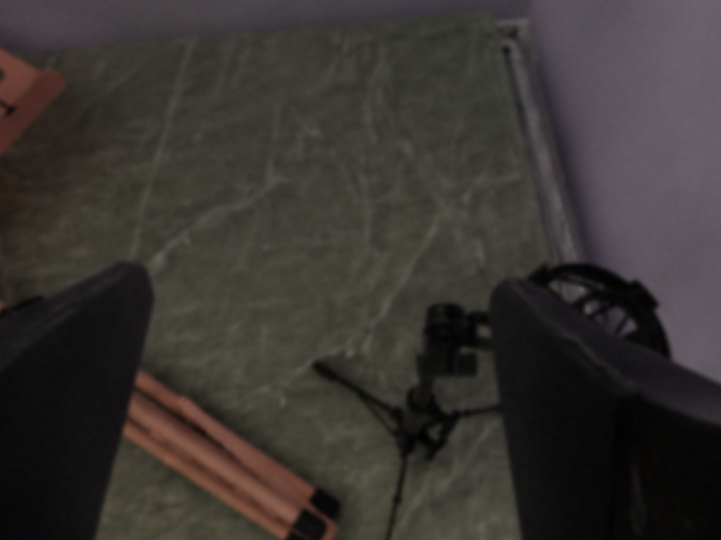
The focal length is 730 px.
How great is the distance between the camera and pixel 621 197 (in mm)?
674

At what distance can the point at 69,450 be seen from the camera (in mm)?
113

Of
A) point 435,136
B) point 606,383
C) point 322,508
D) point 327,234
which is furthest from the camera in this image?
point 435,136

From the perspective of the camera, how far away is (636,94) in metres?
0.619

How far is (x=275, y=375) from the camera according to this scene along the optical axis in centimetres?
65.7

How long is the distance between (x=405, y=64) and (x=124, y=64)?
30.7 centimetres

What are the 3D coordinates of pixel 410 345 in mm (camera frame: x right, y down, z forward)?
(46, 69, 670)

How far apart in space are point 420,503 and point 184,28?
566 mm

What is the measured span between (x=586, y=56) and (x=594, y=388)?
679mm

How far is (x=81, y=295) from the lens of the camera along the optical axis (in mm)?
121

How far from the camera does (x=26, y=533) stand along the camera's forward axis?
10.0cm

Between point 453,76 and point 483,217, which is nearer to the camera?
point 483,217

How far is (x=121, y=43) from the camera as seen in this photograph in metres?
0.812

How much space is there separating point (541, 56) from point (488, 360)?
0.374 m

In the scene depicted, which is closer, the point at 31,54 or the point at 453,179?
the point at 453,179

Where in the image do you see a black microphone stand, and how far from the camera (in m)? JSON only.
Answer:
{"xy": [443, 357], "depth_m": 0.345}

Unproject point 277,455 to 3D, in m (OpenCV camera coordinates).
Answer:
(-0.071, 0.160, 0.627)

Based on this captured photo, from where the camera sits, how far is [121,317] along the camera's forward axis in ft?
0.438
